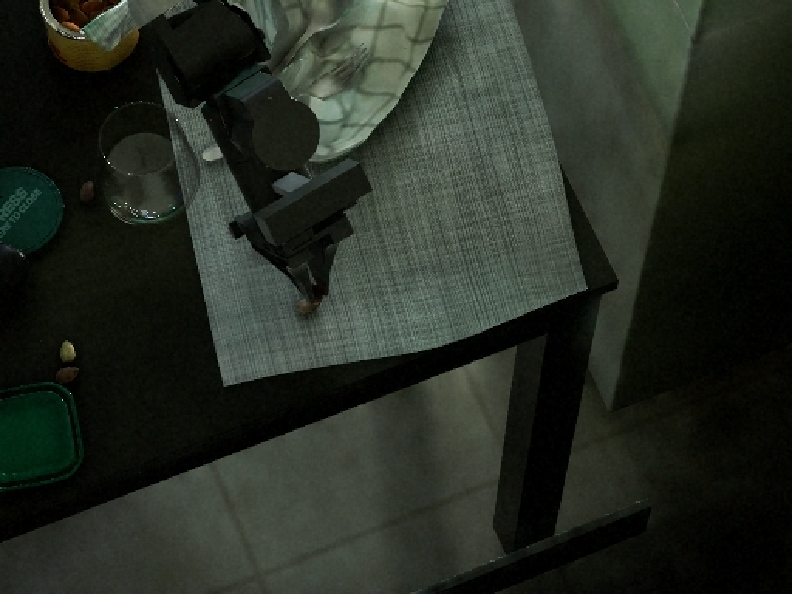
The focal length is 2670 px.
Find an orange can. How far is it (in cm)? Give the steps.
Location: (107, 37)
Edge pixels: (48, 36), (138, 36)
Size in the image = 138 − 48 = 90 px
True size ≈ 8.2 cm
Depth = focal length × true size ÷ size in the image = 2670 × 8.2 ÷ 90 = 243.3 cm
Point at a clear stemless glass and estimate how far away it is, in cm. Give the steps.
Location: (138, 175)
Edge pixels: (141, 227), (154, 103)
Size in the image = √((154 − 141)² + (227 − 103)²) = 125 px
True size ≈ 10.9 cm
Depth = focal length × true size ÷ size in the image = 2670 × 10.9 ÷ 125 = 232.8 cm
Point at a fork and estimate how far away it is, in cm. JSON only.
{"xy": [327, 84], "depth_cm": 237.3}
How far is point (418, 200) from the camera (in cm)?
233.9
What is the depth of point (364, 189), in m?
2.104
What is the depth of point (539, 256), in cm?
231.6
